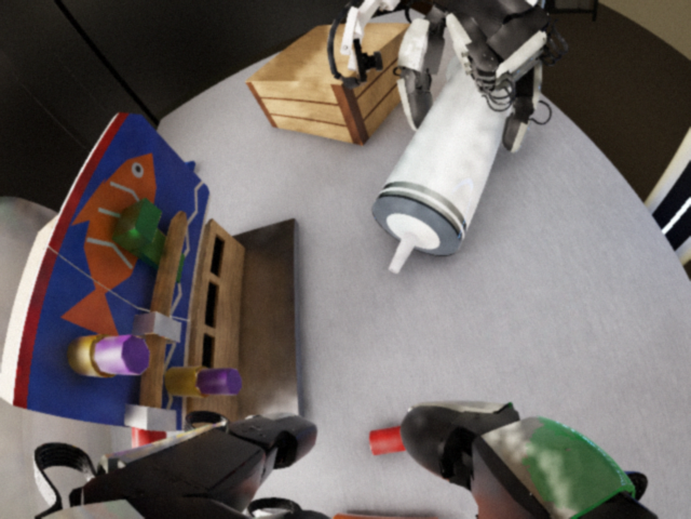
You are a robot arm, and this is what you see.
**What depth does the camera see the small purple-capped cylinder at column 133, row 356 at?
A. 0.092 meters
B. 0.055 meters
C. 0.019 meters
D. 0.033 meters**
A. 0.092 meters

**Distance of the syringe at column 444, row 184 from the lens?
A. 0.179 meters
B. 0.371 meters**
A. 0.179 meters

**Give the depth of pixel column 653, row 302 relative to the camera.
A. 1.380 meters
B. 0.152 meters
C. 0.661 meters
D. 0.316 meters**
B. 0.152 meters

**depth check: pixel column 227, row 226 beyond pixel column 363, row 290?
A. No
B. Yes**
B. Yes

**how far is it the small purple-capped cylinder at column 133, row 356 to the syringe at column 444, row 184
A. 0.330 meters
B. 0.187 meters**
B. 0.187 meters

